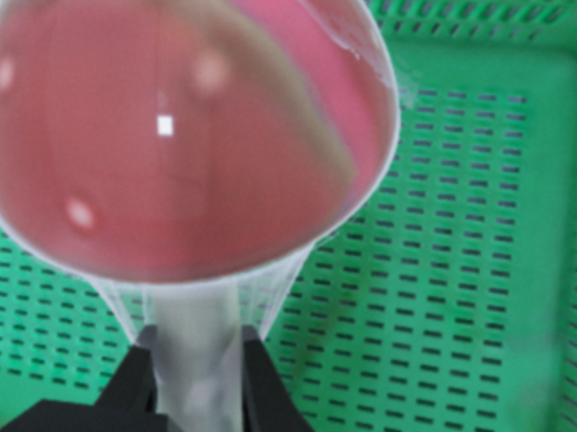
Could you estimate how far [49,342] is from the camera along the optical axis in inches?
9.51

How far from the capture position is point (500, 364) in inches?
9.28

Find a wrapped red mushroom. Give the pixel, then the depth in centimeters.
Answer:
(200,169), 7.5 centimeters

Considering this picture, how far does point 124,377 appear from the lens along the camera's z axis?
0.11m

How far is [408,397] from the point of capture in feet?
0.78

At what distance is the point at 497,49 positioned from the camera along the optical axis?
0.718 feet

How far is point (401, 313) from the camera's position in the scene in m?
0.24
